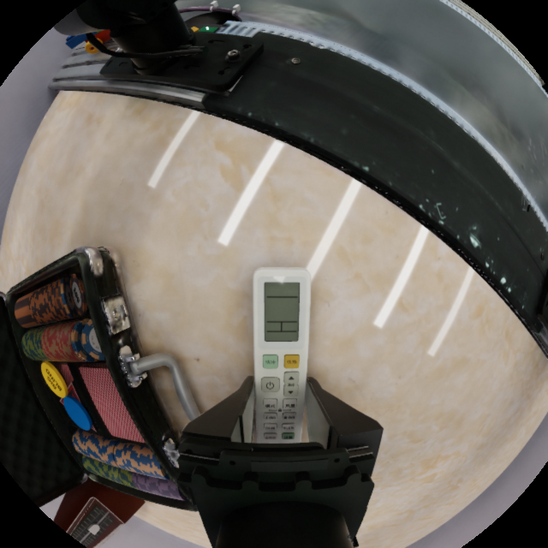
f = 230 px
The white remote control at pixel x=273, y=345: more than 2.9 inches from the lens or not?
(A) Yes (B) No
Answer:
(A) Yes
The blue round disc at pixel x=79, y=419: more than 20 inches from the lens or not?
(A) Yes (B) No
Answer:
(B) No
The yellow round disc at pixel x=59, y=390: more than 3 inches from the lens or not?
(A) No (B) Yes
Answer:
(B) Yes
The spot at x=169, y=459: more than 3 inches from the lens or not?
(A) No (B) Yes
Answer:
(B) Yes
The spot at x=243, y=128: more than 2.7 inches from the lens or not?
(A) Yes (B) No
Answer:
(A) Yes
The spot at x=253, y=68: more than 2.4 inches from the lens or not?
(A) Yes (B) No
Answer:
(A) Yes
